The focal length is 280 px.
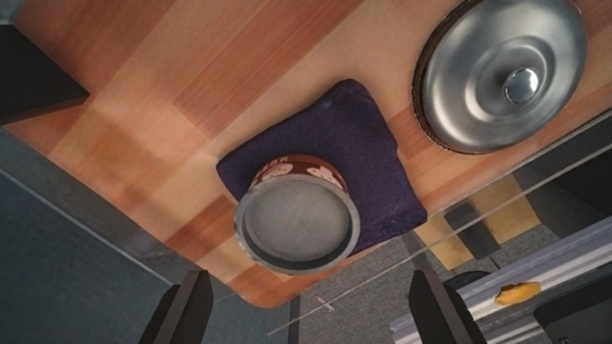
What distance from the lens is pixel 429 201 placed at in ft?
0.628

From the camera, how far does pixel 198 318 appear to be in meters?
0.107

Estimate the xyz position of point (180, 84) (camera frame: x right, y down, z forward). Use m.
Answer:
(-0.069, -0.048, 0.156)

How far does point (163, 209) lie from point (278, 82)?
11.8cm

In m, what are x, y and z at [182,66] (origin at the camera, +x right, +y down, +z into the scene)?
(-0.067, -0.057, 0.152)

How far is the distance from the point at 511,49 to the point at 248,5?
0.424ft

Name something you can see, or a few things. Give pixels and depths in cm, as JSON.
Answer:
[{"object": "dark purple cloth", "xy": [358, 158], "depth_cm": 16.4}, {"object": "silver pot lid", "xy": [523, 76], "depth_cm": 13.2}]

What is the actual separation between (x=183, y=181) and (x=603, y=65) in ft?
0.820

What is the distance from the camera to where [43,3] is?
0.455ft

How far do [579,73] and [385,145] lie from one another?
102 mm

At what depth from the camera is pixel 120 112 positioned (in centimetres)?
16.4

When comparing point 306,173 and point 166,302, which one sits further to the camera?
point 306,173

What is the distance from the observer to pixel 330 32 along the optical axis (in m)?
0.144

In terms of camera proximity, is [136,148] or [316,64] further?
[136,148]

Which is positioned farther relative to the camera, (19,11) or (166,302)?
(19,11)

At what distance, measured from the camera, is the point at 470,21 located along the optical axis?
134 mm

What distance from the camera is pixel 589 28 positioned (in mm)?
143

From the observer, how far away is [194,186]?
18.6cm
